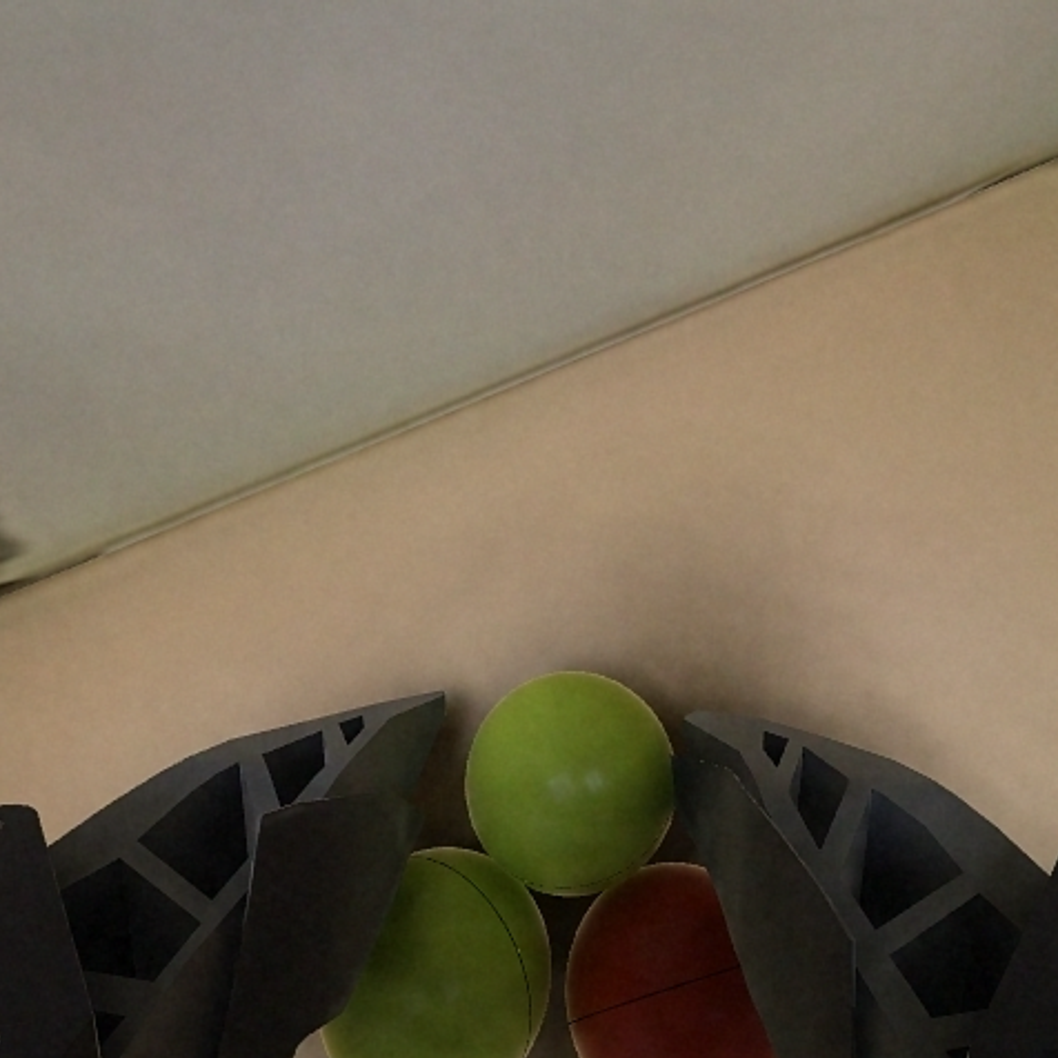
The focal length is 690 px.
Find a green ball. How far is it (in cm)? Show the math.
Pixel: (590, 825)
Endpoints: (569, 671), (569, 895)
Apparent span = 895 - 671 = 224 px
Real span: about 3.2 cm
Distance = focal length * real span / apparent span = 690 * 3.2 / 224 = 9.9 cm
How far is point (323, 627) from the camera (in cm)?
13.7
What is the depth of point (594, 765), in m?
0.097
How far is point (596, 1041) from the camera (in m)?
0.092
